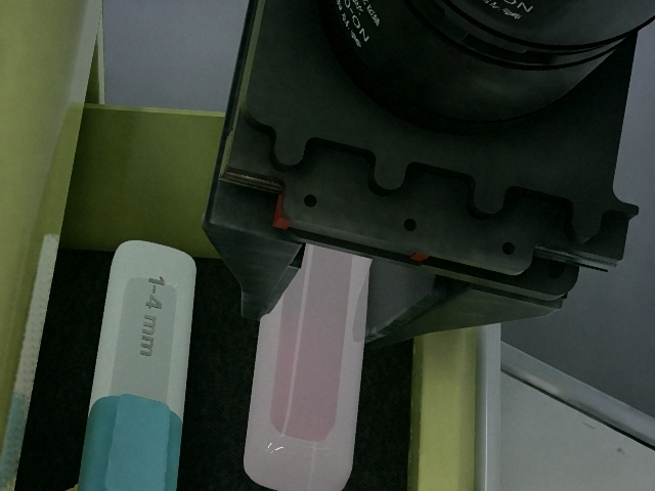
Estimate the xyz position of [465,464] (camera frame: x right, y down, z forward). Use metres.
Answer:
(0.032, 0.051, 0.599)

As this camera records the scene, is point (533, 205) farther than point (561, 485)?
No

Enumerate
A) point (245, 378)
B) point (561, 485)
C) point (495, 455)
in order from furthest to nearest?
1. point (561, 485)
2. point (245, 378)
3. point (495, 455)

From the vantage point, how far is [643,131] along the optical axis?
0.80 m

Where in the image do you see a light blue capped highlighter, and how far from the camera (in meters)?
(135, 348), 0.663 meters

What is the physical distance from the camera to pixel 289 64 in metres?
0.50

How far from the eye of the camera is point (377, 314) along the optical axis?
1.882 feet

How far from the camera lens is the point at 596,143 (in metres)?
0.51

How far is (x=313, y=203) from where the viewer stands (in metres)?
0.50

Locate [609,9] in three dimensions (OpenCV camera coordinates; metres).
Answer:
(0.046, -0.039, 0.425)

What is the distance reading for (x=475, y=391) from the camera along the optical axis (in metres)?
0.62

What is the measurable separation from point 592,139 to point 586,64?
1.74 inches

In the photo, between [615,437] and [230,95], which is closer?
[230,95]

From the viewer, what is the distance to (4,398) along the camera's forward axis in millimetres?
552

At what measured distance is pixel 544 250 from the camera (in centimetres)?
51.1

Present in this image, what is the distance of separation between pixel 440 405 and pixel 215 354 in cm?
10.5

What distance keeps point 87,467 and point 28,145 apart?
81 mm
